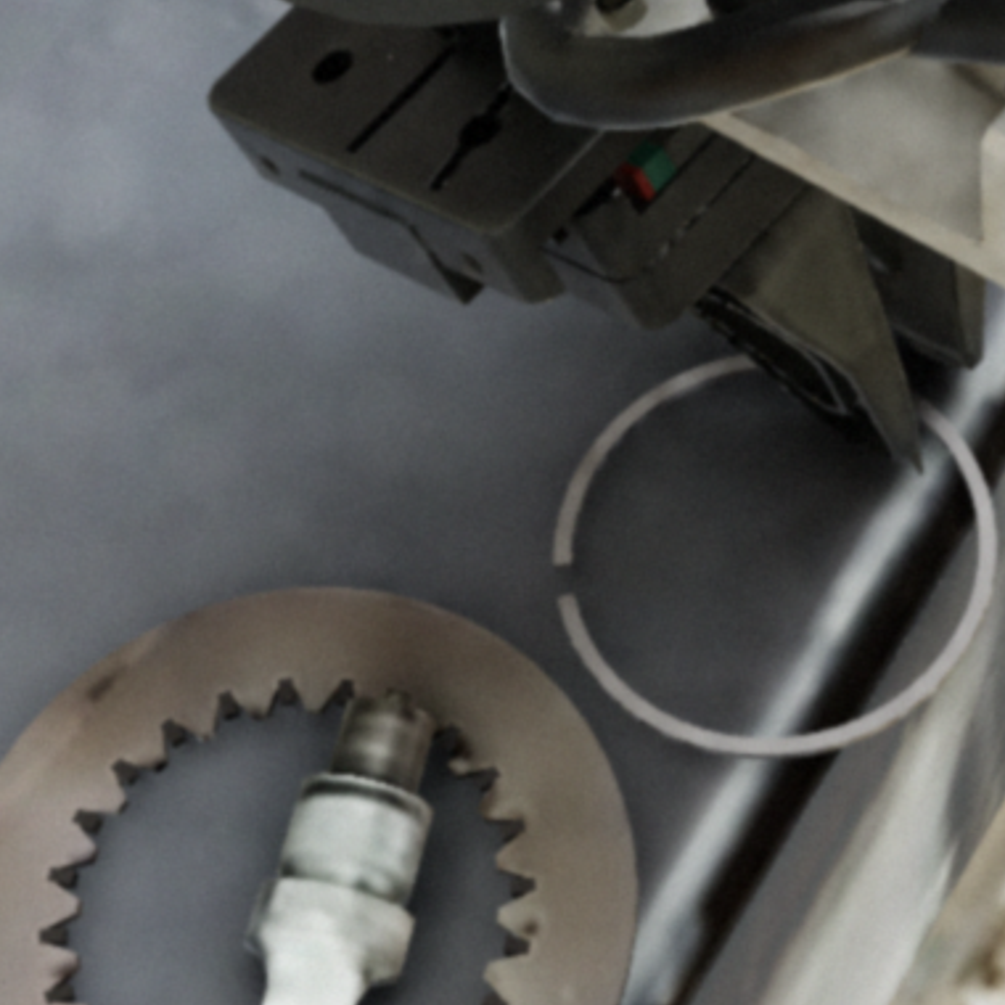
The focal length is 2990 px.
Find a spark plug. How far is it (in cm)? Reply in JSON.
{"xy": [329, 866], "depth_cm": 39.9}
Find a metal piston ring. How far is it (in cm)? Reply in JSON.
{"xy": [982, 575], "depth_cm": 42.7}
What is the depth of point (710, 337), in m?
0.448
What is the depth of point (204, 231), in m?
0.461
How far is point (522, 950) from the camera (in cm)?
40.8
